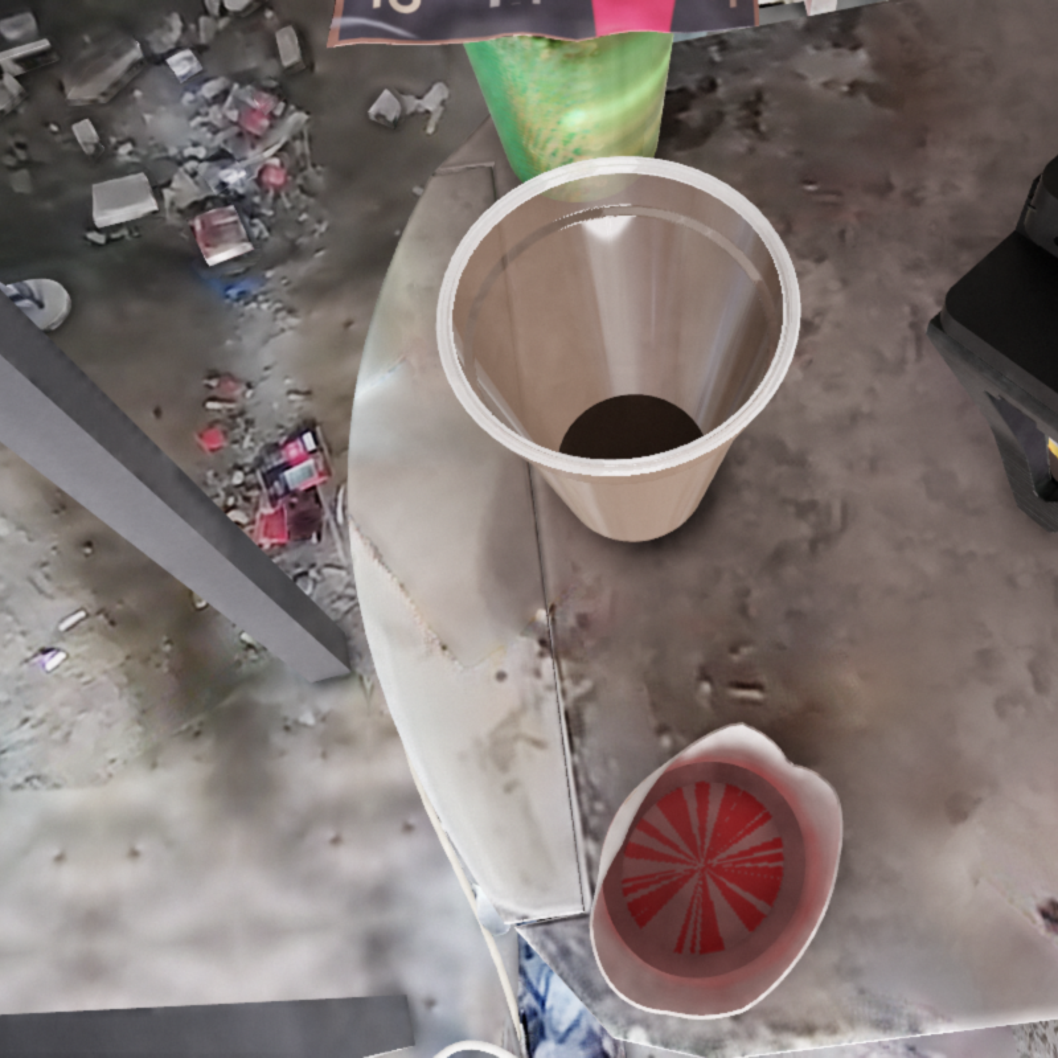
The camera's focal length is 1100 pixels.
- Check whether the width of the red white container located at (728, 927) is under 10 centimetres. Answer yes or no.
- Yes.
- how far between the clear cup located at (571, 303) and the red white container located at (728, 927)
A rough figure will do.
- Approx. 16 centimetres.
